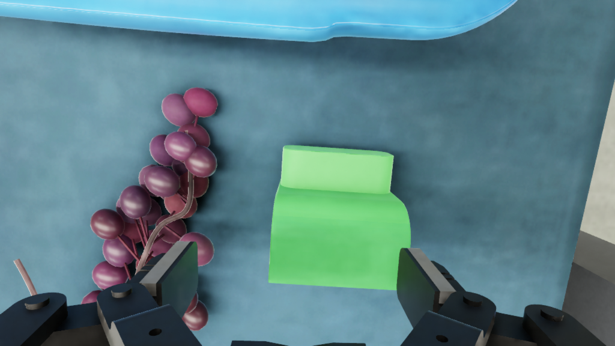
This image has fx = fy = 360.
Operator: Camera distance of the grapes at (194, 166)? (in centimeters)
Robot: 19.3 cm.
Operator: Measure the straight-line distance from the surface at (543, 256) to the surface at (106, 36). (in centimeters)
Robot: 29.7 cm.
Operator: Checking: how far is the green block at (335, 197) from my camera right now? (in centimeters)
Robot: 17.4 cm.
Operator: Who is nearer to the camera, the surface at (293, 154) or the surface at (481, 246)?
Robot: The surface at (293, 154).
Operator: For this image, determine the depth of the surface at (5, 333). (in centimeters)
Robot: 7.9 cm.
Operator: For this image, determine the depth of the surface at (543, 256). (in centimeters)
Robot: 23.0 cm.
Operator: What's the camera depth reading for the surface at (106, 36)? (in centimeters)
Robot: 20.4 cm.
Operator: What's the camera depth reading for the surface at (507, 130)? (in centimeters)
Robot: 21.7 cm.
